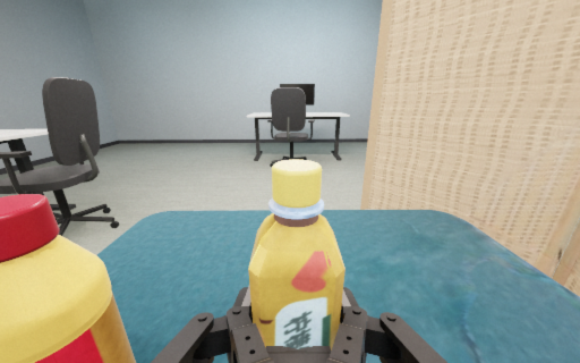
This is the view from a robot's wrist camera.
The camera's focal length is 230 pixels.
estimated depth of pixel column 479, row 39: 53.7 cm
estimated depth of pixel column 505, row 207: 56.4 cm
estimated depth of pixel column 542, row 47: 46.6 cm
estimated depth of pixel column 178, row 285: 31.9 cm
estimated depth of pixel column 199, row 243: 41.2 cm
